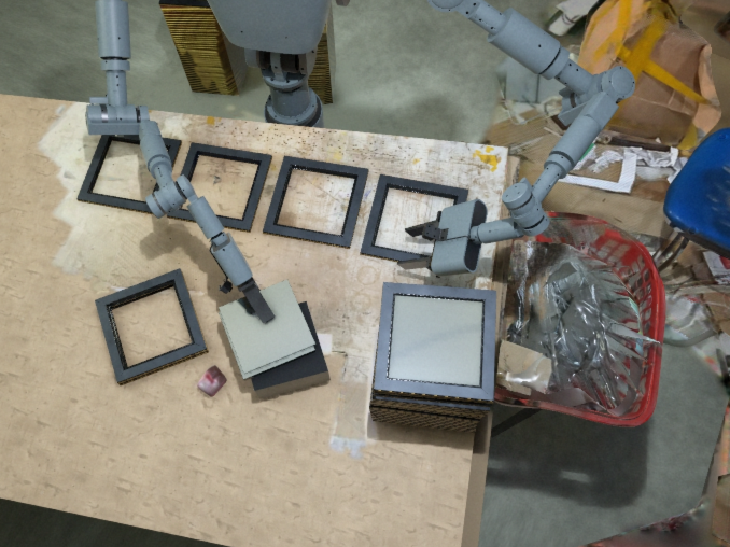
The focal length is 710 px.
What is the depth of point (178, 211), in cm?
170.7
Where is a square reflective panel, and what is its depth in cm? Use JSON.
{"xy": [256, 347], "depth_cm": 148.3}
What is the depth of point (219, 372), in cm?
154.1
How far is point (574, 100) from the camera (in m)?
1.476
